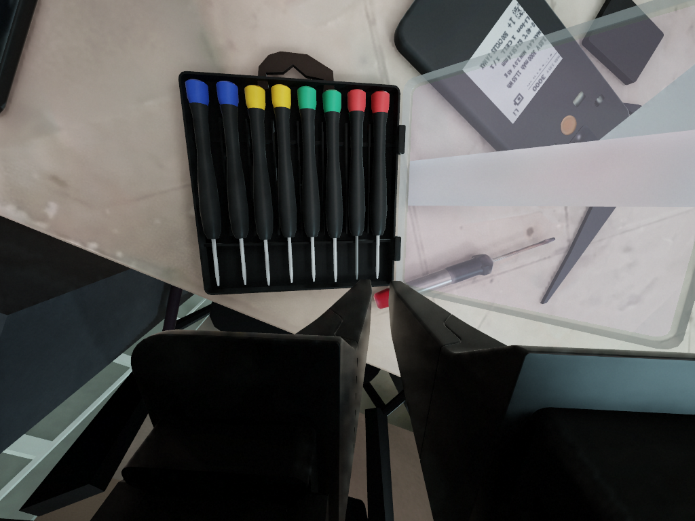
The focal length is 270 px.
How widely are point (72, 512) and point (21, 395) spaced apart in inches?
51.61

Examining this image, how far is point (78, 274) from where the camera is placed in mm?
221

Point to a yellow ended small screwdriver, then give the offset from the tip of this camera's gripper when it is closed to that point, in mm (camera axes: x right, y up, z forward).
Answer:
[256, 96], offset (-61, 99, 31)

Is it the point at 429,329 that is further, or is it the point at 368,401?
the point at 368,401

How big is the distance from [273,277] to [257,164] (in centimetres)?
6.9

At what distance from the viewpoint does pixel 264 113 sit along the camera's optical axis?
0.478ft

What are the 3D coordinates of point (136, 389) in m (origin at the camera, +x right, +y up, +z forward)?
(-0.247, -0.151, 0.311)

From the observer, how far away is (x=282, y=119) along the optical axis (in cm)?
14.5

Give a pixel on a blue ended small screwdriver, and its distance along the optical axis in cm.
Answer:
(239, 196), 14.9 cm

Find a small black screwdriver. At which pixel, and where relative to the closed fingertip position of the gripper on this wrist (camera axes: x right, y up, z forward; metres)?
[355,108], offset (-0.008, 0.098, 0.040)

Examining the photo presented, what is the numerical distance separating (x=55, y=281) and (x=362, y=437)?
3.198ft

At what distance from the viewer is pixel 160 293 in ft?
1.231

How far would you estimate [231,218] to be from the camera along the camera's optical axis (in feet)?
0.498

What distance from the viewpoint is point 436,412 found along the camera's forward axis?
0.059 metres

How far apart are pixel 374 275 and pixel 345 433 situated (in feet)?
0.451

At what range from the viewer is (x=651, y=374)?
3.3cm

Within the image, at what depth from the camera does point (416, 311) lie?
74mm

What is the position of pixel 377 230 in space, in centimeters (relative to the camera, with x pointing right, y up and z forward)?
(1.8, 1.9, 16.6)

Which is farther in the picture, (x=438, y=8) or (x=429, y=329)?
(x=438, y=8)

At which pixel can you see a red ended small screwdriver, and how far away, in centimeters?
[379,202], 16.1 centimeters

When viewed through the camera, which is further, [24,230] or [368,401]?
[368,401]
